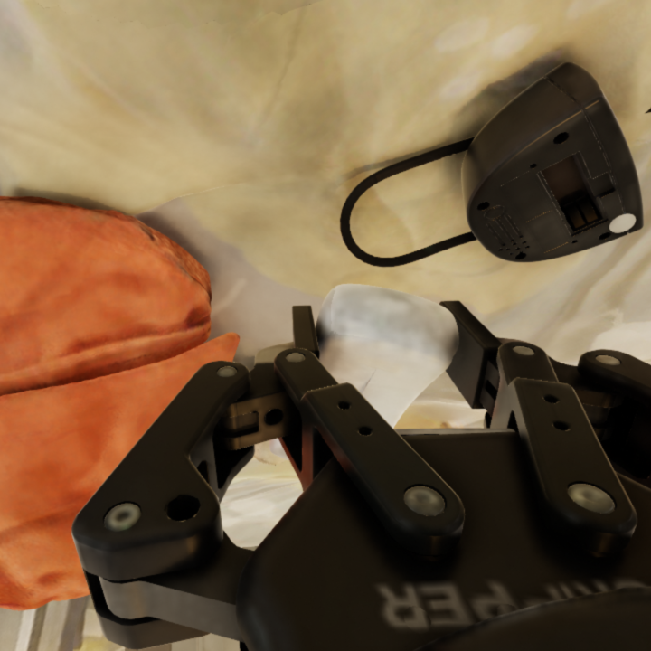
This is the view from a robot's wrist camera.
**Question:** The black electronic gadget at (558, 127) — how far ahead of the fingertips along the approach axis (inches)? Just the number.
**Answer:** 1.5

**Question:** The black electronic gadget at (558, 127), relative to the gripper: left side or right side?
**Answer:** right

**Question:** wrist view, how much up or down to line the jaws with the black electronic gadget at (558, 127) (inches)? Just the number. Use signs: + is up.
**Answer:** 2.7

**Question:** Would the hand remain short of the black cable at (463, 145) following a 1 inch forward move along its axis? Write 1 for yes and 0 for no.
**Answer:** 1

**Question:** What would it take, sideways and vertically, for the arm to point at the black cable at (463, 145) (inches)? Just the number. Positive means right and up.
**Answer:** 2.2, 2.3

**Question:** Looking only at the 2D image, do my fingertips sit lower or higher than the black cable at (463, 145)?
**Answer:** lower

